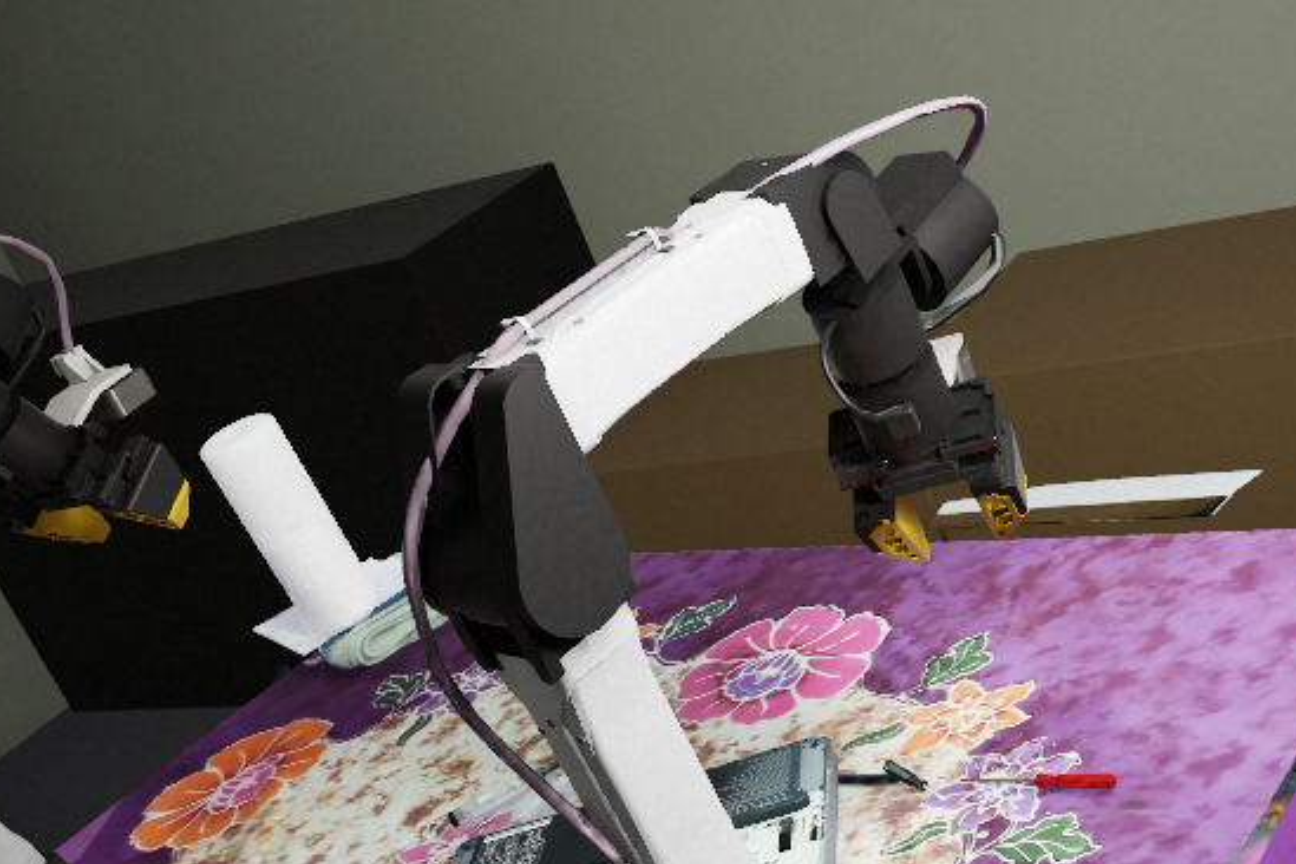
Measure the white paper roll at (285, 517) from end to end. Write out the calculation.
Physical size: about 22.7 cm
Edge pixels: (230, 425), (351, 627)
Size in pixels = sqrt((351 - 230)^2 + (627 - 425)^2) = 235 px
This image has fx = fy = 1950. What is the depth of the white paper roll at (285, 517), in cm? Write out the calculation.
Depth = focal length * physical size / size in pixels = 1950 * 22.7 / 235 = 188.4 cm
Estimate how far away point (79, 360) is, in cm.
150.5
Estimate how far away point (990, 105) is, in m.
3.032
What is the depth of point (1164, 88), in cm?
288.9
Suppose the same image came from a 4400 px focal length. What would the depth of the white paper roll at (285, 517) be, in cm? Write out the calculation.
Depth = focal length * physical size / size in pixels = 4400 * 22.7 / 235 = 425.0 cm
